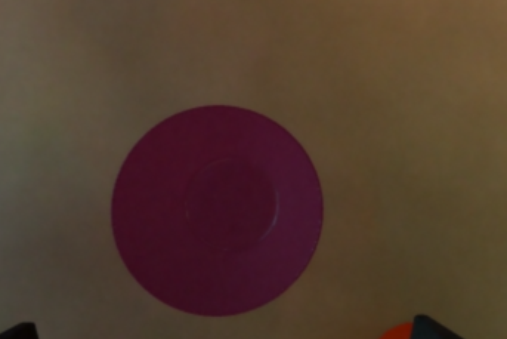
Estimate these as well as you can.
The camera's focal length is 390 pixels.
1. how far left-right is the purple cup at (x=229, y=210) relative to the hand
(in cm) Round it.
It comes to 1 cm to the left.
2. Along the gripper's axis, how far is the purple cup at (x=229, y=210) ahead of the jaws in cm? Round it.
Estimated 12 cm.
